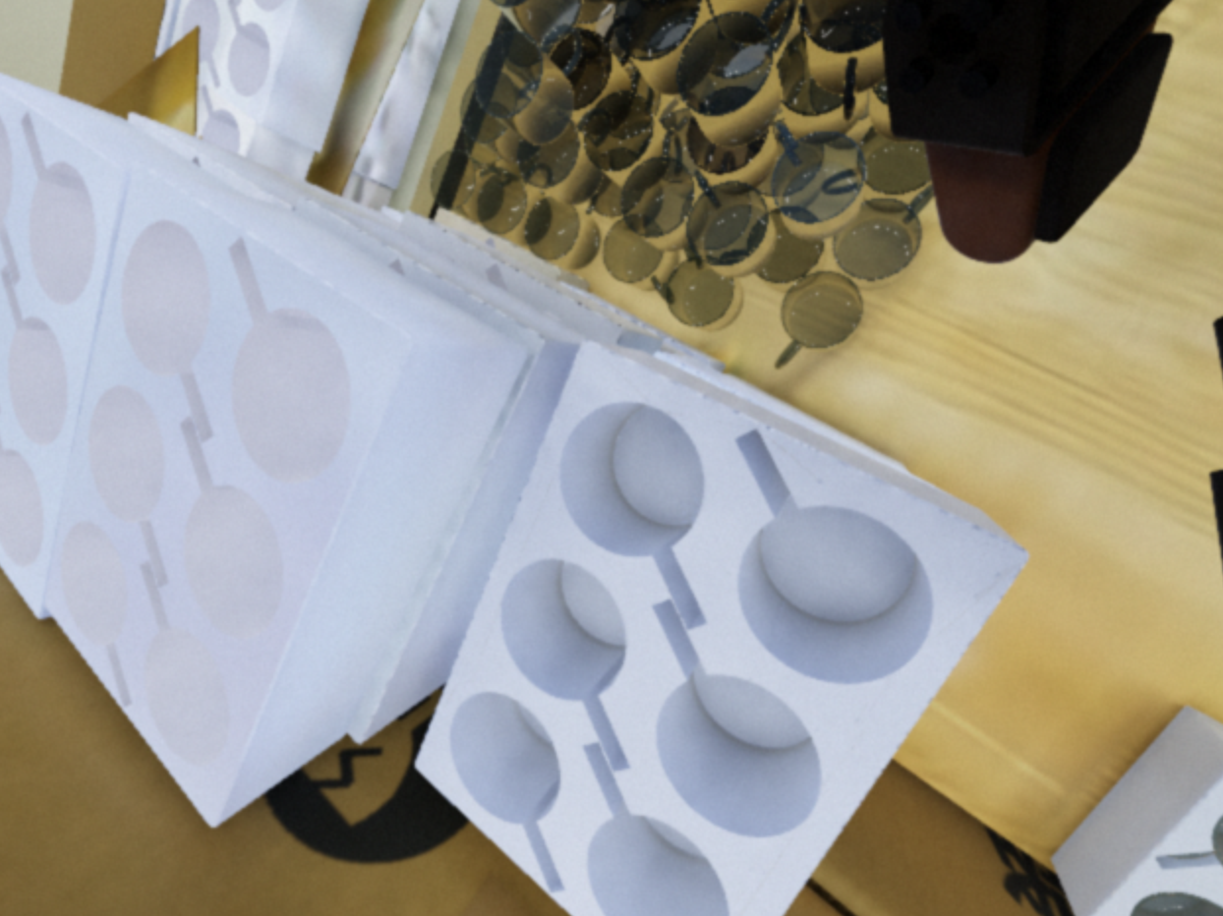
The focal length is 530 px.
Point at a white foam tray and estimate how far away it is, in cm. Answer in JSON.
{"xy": [820, 598], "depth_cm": 21.3}
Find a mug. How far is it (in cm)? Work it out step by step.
Position in the image: (525, 73)
Endpoints: (476, 73), (572, 87)
Size in the image = √((572 - 476)² + (87 - 73)²) = 97 px
Physical size ≈ 6.7 cm
Depth = focal length · physical size / size in the image = 530 · 6.7 / 97 = 36.6 cm
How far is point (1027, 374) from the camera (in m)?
0.37
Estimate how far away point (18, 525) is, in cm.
26.8
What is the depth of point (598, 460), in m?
0.23
